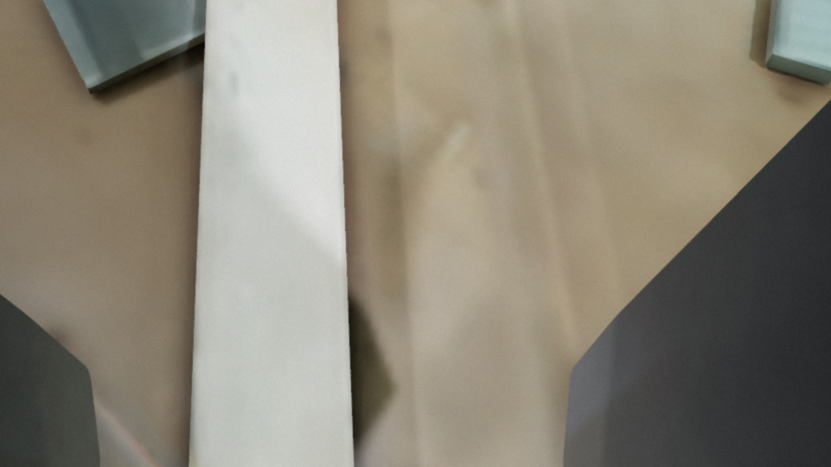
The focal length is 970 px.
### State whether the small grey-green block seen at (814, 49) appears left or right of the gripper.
right

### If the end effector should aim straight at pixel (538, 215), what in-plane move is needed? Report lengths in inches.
right: 1.2 in, then up: 0.1 in

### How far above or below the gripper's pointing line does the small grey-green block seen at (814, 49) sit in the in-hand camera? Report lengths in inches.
up: 0.9 in

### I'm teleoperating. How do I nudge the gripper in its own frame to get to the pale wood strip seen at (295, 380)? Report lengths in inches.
left: 0.2 in, then down: 0.5 in, then forward: 1.1 in

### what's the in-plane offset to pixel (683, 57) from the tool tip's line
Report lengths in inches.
right: 2.2 in, then up: 0.8 in

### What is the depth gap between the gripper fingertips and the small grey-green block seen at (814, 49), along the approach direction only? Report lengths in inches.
2.8 in

